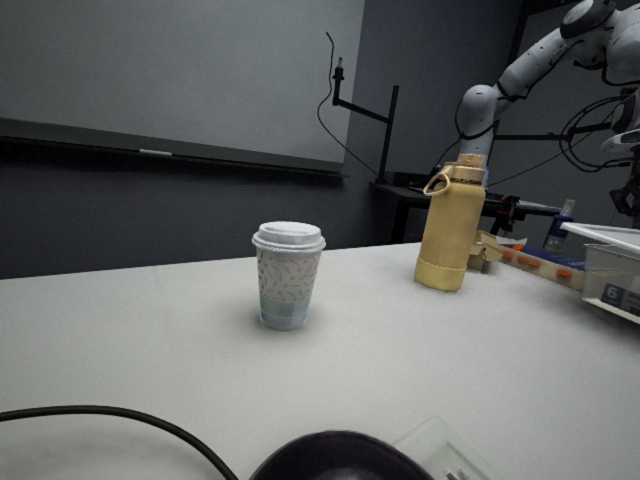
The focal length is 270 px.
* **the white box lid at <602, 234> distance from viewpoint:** 45.3 centimetres
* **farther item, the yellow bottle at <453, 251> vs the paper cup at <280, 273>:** the yellow bottle
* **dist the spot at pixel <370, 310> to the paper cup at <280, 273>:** 18.2 centimetres
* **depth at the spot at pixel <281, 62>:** 142.1 centimetres
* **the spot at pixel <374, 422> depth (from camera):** 24.0 centimetres
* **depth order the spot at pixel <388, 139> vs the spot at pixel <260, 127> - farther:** the spot at pixel <388, 139>
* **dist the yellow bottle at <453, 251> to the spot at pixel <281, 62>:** 138.1 centimetres
